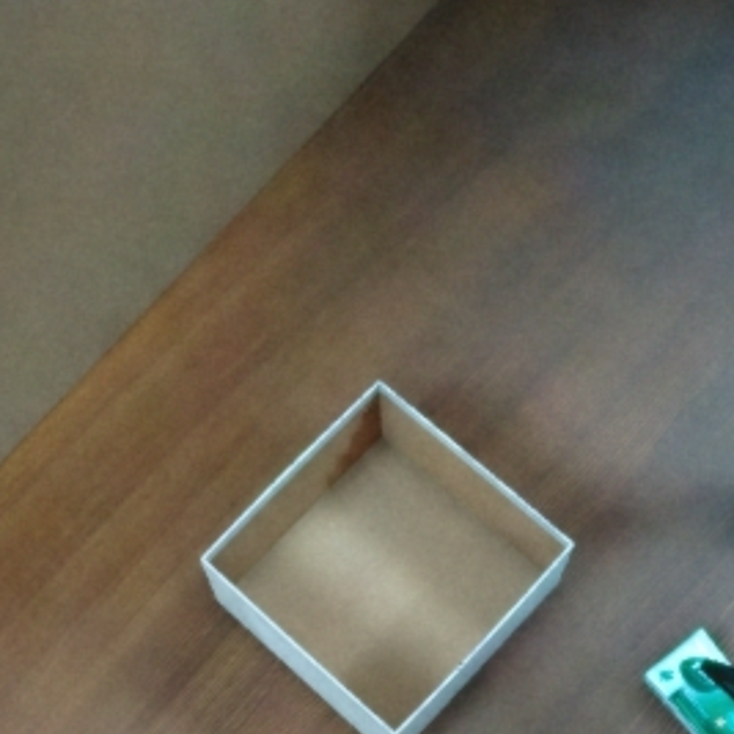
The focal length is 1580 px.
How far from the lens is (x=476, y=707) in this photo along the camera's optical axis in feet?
3.764

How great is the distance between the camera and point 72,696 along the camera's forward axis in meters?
1.156

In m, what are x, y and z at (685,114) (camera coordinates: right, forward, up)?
(0.266, 1.347, 0.210)

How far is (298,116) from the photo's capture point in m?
1.301

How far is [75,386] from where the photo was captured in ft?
4.125

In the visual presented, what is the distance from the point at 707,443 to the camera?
4.027ft

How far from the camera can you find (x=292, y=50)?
1220 millimetres

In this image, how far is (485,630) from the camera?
3.831 ft

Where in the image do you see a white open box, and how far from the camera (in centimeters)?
(364, 619), 117.3 centimeters

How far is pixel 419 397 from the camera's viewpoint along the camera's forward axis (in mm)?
1248
